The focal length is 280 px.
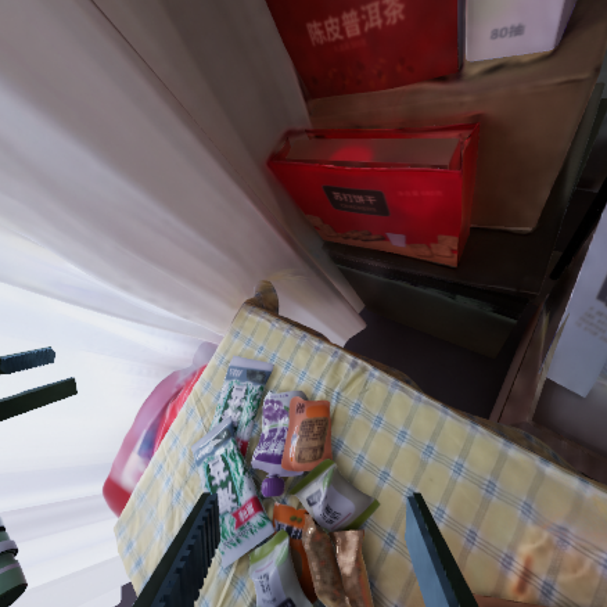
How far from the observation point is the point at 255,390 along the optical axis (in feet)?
1.298

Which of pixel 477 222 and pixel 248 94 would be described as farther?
pixel 477 222

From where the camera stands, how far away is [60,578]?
0.794m

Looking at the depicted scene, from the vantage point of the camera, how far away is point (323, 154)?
0.454 metres

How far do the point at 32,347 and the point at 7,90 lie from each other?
366 millimetres

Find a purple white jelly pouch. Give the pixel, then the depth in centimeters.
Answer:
[273,433], 35.6 centimeters

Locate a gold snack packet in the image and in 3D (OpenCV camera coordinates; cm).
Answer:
(327, 589), at (2.5, 27.4, 25.6)

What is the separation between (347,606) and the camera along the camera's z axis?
25.2 cm

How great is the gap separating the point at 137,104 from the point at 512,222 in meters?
0.572

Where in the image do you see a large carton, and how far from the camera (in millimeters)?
(525, 140), 343 millimeters

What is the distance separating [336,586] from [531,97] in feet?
1.830

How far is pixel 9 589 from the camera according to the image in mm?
387

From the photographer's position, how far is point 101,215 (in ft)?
1.097

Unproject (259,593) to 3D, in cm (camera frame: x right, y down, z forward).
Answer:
(-4.2, 29.6, 27.8)

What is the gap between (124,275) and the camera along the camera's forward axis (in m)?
0.371

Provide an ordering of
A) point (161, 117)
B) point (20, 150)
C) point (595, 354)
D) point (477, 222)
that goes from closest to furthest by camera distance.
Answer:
1. point (20, 150)
2. point (161, 117)
3. point (595, 354)
4. point (477, 222)

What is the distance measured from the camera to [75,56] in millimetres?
278

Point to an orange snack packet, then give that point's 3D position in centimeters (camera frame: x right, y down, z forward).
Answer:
(311,449), at (1.1, 17.1, 31.9)

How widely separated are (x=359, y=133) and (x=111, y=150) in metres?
0.335

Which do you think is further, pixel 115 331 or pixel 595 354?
pixel 115 331

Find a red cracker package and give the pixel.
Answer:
(441, 225)

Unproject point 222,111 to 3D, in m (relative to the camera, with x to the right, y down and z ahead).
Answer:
(-0.110, -0.268, 0.405)

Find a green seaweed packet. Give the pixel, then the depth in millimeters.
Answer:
(214,458), 378 millimeters
